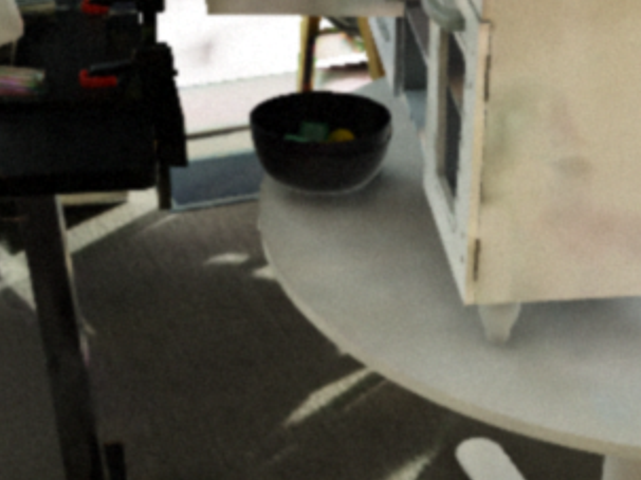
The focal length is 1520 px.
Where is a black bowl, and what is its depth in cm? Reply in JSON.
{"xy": [377, 117], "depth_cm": 185.7}
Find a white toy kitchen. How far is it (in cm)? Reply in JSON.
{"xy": [614, 79], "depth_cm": 139.0}
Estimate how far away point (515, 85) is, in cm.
137.5
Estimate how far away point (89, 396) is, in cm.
194.8
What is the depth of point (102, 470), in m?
2.01
